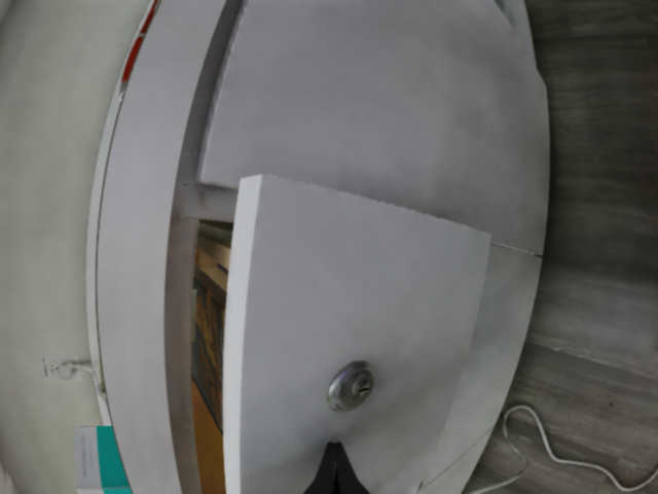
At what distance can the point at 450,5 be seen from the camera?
0.262m

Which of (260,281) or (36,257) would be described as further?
(36,257)

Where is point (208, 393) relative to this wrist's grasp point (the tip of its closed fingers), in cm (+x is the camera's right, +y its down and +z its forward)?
(-15.7, 9.8, 22.0)

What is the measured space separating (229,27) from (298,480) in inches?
10.21

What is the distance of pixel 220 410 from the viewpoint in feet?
0.940

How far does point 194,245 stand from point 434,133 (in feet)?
0.743

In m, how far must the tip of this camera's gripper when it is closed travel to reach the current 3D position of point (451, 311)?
0.096

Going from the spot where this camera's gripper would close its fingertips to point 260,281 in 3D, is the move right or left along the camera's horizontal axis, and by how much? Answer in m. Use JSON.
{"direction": "left", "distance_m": 0.022}

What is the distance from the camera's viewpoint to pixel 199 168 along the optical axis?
0.495 ft

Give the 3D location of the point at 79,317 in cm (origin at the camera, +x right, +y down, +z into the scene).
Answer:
(-60.8, 17.2, 53.7)

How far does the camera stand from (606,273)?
0.507 m

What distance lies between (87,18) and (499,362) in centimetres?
122.9

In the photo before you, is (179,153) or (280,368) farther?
(179,153)

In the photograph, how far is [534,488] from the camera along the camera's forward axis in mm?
523

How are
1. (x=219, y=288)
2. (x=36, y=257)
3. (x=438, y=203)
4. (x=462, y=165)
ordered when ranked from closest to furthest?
(x=438, y=203)
(x=462, y=165)
(x=219, y=288)
(x=36, y=257)

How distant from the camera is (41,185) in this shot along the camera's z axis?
1.470 ft

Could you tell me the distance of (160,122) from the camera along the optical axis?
4.97 inches

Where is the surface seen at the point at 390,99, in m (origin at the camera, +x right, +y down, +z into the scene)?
(0.049, -0.118, 0.216)

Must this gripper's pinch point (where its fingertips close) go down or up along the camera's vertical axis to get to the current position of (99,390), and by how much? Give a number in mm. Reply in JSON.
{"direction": "down", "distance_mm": 208}

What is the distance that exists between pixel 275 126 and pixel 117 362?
0.162 m

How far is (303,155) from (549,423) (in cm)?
90.0

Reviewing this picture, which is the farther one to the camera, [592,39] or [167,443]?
[592,39]

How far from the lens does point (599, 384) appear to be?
471mm

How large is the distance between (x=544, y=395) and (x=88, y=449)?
93.3 centimetres

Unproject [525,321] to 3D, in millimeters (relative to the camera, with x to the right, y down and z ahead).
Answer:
(442, 167, 557)

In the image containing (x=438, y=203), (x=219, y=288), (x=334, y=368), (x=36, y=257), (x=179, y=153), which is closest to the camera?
(x=334, y=368)

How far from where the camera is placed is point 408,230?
12.1 centimetres
